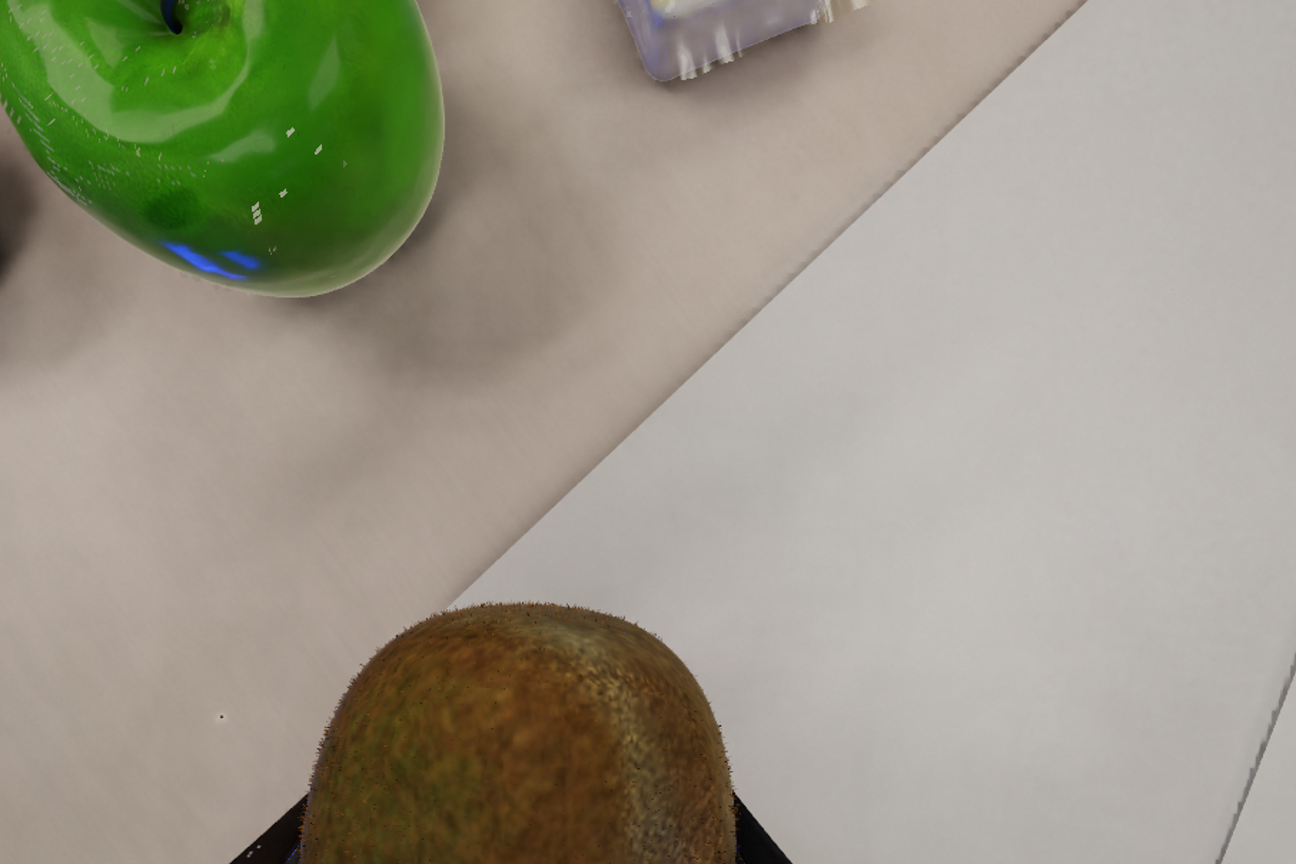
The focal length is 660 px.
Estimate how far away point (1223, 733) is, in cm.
17.3
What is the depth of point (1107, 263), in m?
0.174
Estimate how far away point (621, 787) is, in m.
0.070
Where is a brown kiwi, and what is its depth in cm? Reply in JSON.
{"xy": [578, 843], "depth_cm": 6.7}
